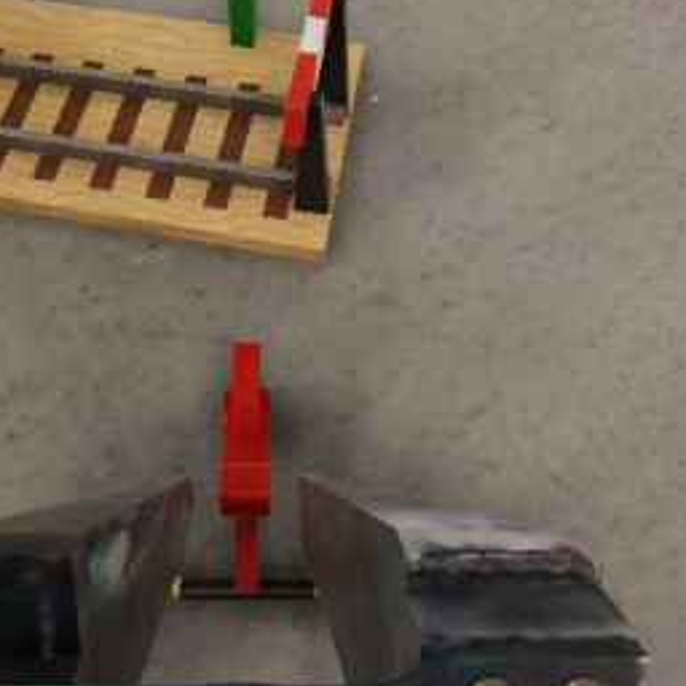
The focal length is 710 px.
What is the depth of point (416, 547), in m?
0.103
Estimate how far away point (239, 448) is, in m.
0.188
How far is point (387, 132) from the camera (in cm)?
28.4
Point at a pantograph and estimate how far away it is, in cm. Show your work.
Pixel: (250, 443)
Edge pixels: (245, 343), (245, 599)
Size in the image = 599 − 343 = 256 px
Actual size ≈ 7.2 cm
Distance from the camera = focal length × actual size / size in the image = 710 × 7.2 / 256 = 20.0 cm
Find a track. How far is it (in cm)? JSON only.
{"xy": [113, 151], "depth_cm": 26.0}
